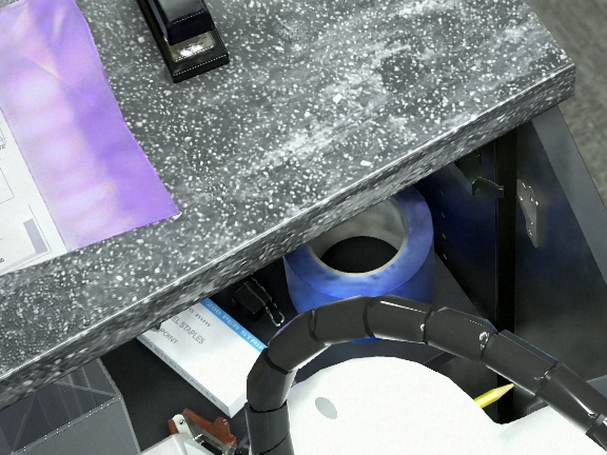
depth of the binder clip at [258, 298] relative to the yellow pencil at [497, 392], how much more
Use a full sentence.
The binder clip at [258, 298] is farther from the camera than the yellow pencil at [497, 392] by 0.9 feet.
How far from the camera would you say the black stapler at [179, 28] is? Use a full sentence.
The distance from the camera to the black stapler at [179, 28] is 4.6 feet.
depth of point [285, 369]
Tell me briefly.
Point [285, 369] is at a depth of 2.6 feet.
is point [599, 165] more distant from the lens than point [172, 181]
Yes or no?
Yes.
